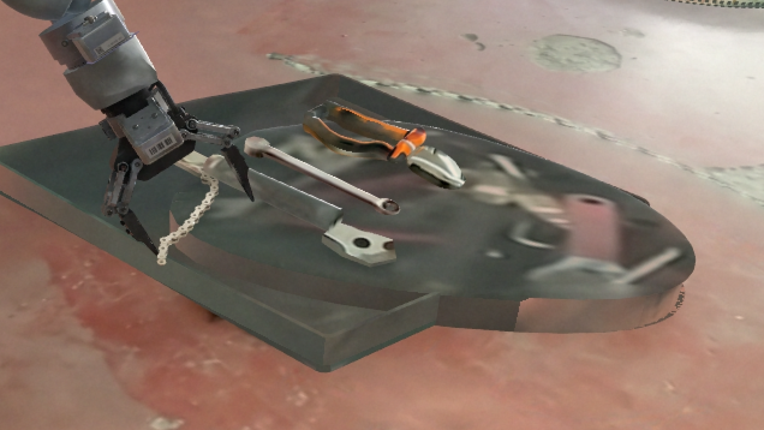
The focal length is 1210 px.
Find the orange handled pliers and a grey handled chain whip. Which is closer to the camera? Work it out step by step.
Orange handled pliers: pixel (435, 160), depth: about 133.9 cm
Grey handled chain whip: pixel (383, 251), depth: about 120.4 cm
Compare the depths: 120.4 < 133.9
Closer: grey handled chain whip
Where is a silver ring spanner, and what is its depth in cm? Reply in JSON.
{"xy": [255, 147], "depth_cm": 132.3}
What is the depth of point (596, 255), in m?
1.242
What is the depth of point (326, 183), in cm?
129.3
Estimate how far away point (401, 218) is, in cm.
126.1
